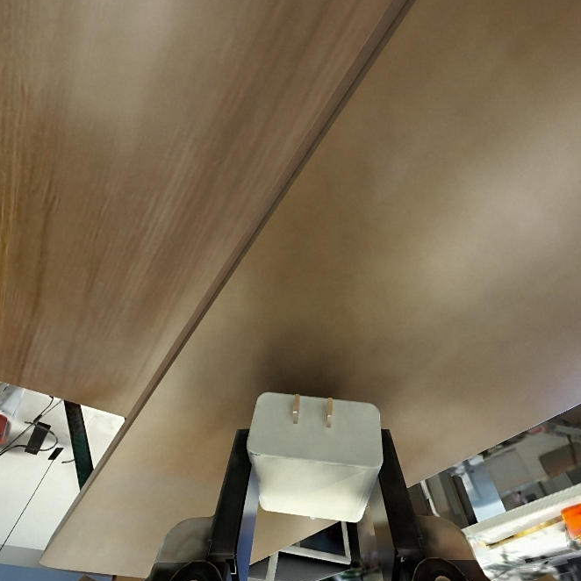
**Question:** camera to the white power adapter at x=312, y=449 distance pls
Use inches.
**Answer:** 3.6

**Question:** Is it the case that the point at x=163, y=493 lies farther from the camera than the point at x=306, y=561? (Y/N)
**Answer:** N

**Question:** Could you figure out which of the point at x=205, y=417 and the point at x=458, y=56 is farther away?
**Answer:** point at x=205, y=417

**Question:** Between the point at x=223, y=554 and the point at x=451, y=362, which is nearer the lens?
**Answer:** point at x=223, y=554

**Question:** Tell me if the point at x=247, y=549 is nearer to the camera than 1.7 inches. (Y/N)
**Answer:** N

